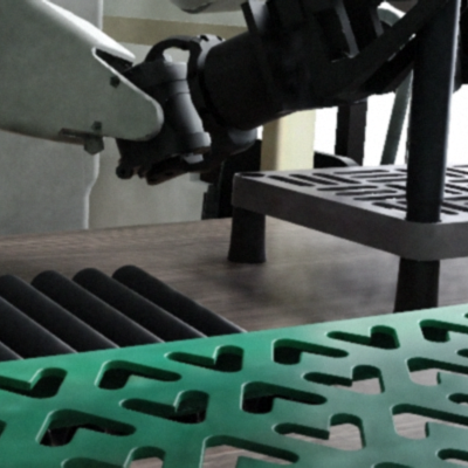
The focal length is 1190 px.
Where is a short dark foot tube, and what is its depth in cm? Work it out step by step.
Pixel: (241, 239)
Endpoints: (230, 234), (265, 238)
Size in pixels = sqrt((265 - 230)**2 + (238 - 234)**2) = 35 px
Physical size ~ 2.4 cm
Depth = focal length * physical size / size in pixels = 1190 * 2.4 / 35 = 81.6 cm
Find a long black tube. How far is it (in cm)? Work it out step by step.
Pixel: (426, 95)
Endpoints: (420, 222), (438, 11)
Size in pixels = sqrt((438 - 420)**2 + (222 - 11)**2) = 212 px
Physical size ~ 11.6 cm
Depth = focal length * physical size / size in pixels = 1190 * 11.6 / 212 = 65.1 cm
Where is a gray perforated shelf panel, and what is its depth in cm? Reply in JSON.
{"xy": [330, 205], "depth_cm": 73.2}
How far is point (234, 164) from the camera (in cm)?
201.6
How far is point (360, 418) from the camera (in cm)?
34.4
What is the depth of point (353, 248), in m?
0.893
